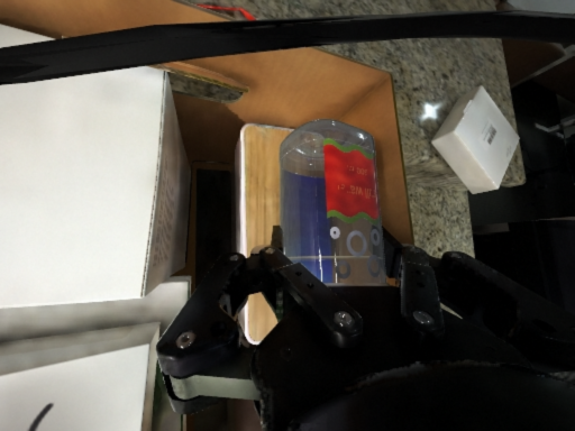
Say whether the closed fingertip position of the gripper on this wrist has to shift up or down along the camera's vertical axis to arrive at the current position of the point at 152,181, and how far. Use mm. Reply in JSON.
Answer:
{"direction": "up", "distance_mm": 34}

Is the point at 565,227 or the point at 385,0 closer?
the point at 385,0

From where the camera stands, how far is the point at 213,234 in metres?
0.282

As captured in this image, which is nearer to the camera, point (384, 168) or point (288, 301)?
point (288, 301)

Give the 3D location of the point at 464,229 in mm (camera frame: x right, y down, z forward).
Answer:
(460, 37, 563)

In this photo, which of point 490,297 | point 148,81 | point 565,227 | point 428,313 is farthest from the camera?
point 565,227

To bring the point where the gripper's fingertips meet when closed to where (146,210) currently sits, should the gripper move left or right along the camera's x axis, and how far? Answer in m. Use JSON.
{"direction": "left", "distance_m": 0.111}

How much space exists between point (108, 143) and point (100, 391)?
130 millimetres

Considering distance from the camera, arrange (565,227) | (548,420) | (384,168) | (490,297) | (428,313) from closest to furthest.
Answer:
1. (548,420)
2. (428,313)
3. (490,297)
4. (384,168)
5. (565,227)

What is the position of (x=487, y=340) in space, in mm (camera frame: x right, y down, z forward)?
(64, 40, 69)

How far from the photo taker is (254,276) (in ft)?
0.367

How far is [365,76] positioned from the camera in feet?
0.543

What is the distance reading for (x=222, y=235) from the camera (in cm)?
28.6

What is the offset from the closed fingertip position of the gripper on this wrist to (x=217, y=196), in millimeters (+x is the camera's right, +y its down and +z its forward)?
(-123, -38, 122)

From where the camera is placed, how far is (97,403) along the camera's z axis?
106mm

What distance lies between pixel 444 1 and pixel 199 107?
63.4 cm

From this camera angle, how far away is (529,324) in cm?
7.1

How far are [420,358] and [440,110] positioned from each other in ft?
1.631

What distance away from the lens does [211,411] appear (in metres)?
0.294

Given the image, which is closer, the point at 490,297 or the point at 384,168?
the point at 490,297

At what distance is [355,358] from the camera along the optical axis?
63 mm

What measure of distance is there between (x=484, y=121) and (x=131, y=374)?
0.566m

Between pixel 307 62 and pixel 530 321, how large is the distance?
17.6 centimetres

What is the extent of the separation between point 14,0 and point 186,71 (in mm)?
84

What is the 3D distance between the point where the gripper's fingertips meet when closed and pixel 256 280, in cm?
7.4

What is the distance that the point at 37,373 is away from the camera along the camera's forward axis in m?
0.099

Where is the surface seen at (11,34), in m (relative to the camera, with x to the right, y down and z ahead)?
(-0.145, -0.096, 0.114)
